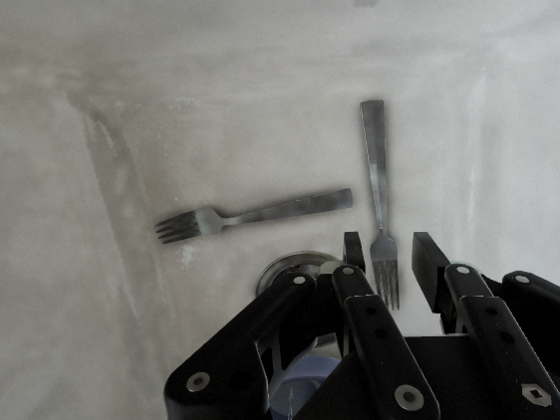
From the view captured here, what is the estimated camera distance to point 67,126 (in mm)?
276

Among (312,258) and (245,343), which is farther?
(312,258)

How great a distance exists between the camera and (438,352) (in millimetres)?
84

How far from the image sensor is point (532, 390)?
0.06 meters

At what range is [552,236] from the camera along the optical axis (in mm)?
210

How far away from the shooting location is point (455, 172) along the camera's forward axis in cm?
27.9

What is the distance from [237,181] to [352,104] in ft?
0.41

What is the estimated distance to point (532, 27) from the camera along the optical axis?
7.10 inches

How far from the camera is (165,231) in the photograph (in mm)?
331

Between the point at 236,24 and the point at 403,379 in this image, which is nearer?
the point at 403,379

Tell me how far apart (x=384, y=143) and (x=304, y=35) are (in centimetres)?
11.6

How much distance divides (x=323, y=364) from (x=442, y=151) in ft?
0.76

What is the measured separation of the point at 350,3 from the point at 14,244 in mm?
265

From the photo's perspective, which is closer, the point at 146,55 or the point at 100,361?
the point at 146,55

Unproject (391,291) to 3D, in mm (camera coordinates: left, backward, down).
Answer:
(-113, -321, 80)

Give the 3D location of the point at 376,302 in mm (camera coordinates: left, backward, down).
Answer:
(-29, -95, 27)

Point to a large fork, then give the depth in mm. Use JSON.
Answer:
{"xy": [387, 254], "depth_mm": 318}

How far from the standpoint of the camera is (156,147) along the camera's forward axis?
11.85 inches

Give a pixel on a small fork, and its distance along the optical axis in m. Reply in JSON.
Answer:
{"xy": [334, 200], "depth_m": 0.300}
